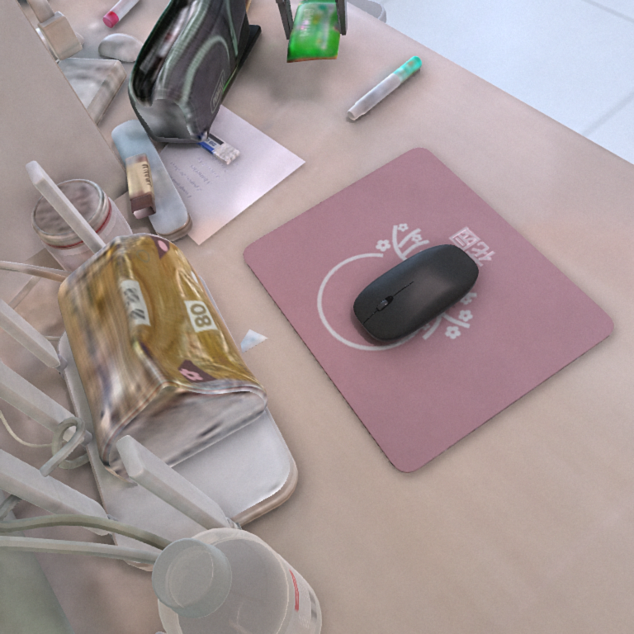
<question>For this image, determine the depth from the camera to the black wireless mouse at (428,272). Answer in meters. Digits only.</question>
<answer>0.536</answer>
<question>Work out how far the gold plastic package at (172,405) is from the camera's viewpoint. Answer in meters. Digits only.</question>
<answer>0.434</answer>
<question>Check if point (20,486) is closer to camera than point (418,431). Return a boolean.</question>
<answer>True</answer>
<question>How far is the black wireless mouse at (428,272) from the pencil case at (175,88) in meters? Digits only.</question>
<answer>0.315</answer>
